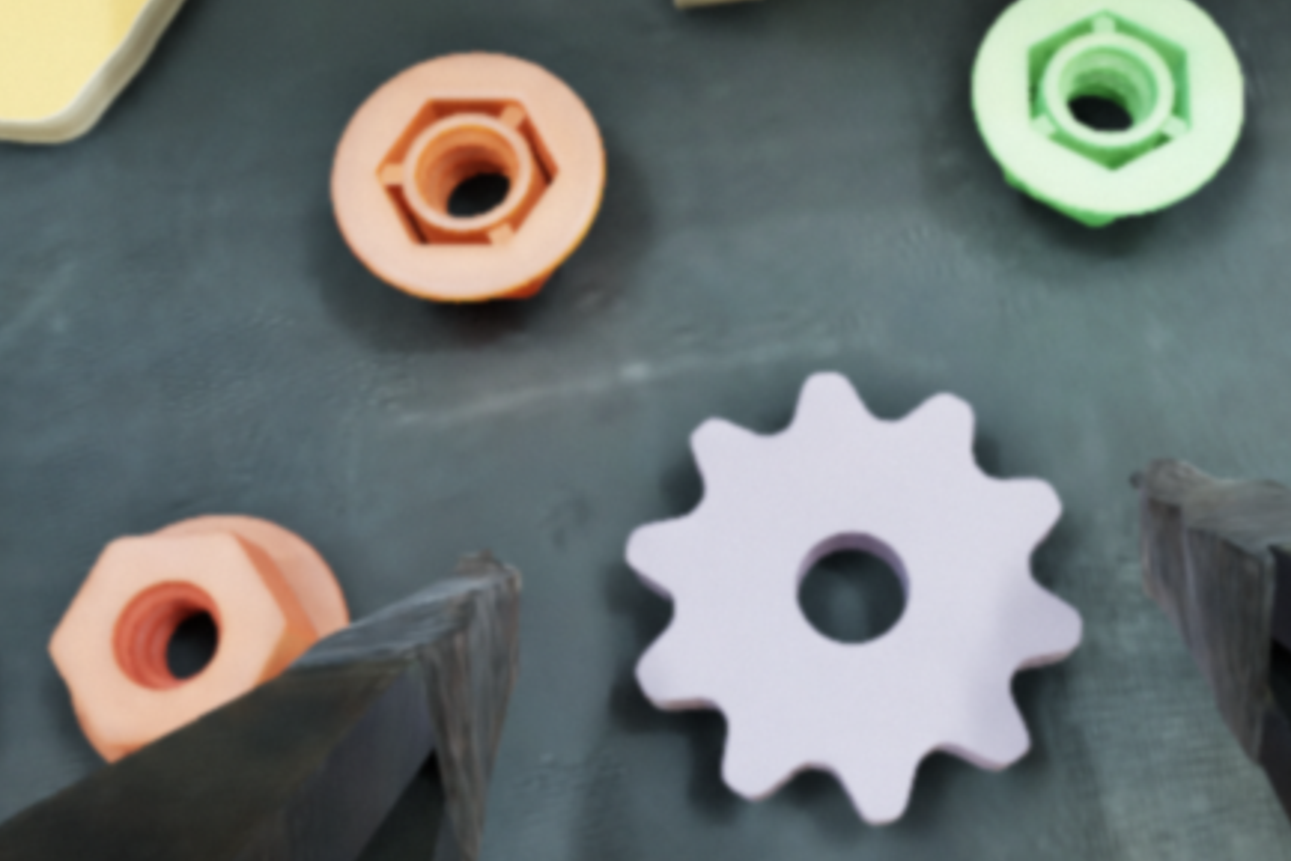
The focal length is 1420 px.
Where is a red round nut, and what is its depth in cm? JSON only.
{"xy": [562, 165], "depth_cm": 17.7}
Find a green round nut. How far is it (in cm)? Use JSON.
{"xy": [1149, 43], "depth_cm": 18.4}
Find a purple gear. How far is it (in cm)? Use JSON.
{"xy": [976, 624], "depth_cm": 16.4}
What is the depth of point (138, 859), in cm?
8.5
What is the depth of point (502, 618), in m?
0.14
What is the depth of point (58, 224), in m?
0.19
